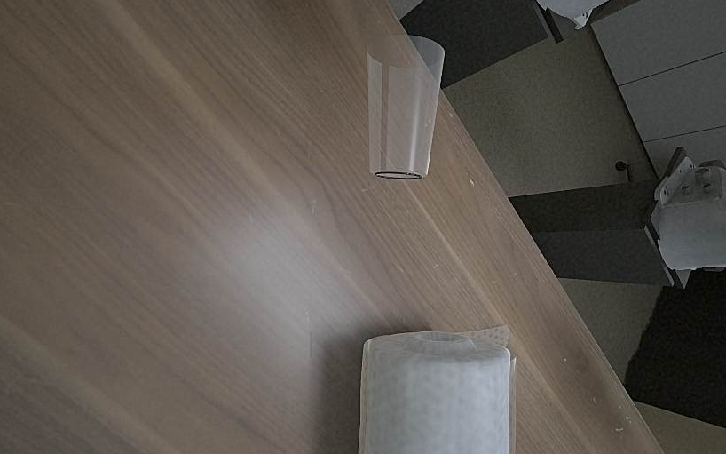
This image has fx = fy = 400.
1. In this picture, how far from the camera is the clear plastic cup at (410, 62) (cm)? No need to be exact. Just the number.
32
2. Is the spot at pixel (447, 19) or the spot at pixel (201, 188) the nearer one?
spot at pixel (201, 188)
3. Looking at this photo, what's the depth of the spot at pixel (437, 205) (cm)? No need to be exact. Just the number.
41
